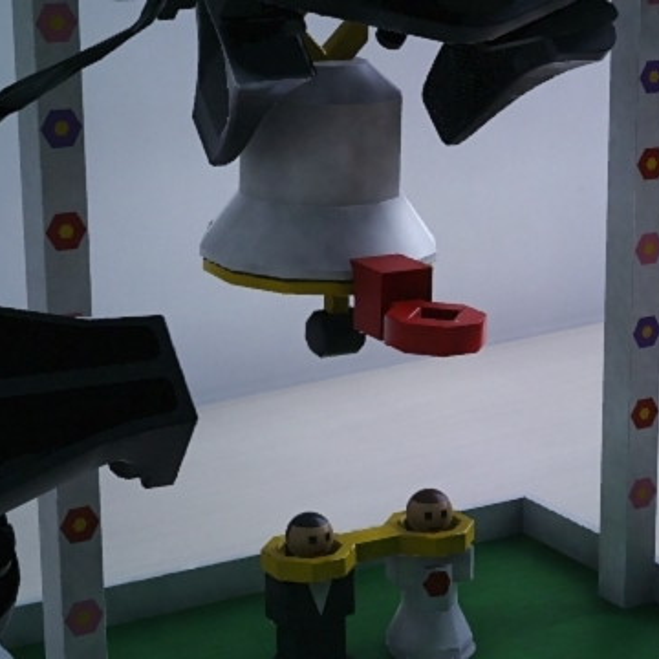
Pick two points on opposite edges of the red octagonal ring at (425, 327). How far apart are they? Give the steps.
Actual size: about 3.0 cm
Edges: (384, 324), (486, 333)
Size in pixels = sqrt((486 - 384)^2 + (333 - 324)^2) = 102 px
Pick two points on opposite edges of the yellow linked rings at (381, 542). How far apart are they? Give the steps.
Actual size: about 7.5 cm
Edges: (261, 566), (473, 524)
Size in pixels = sqrt((473 - 261)^2 + (566 - 524)^2) = 216 px
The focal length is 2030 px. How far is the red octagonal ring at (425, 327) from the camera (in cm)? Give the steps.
Distance = focal length * actual size / size in pixels = 2030 * 3.0 / 102 = 59.7 cm
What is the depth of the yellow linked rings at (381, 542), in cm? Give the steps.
Distance = focal length * actual size / size in pixels = 2030 * 7.5 / 216 = 70.5 cm
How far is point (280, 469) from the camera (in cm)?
91.2
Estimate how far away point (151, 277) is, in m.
0.975
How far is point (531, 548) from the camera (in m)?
0.797
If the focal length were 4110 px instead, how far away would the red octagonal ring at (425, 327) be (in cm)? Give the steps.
Distance = focal length * actual size / size in pixels = 4110 * 3.0 / 102 = 120.9 cm
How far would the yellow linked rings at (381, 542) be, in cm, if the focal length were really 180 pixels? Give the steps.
Distance = focal length * actual size / size in pixels = 180 * 7.5 / 216 = 6.2 cm
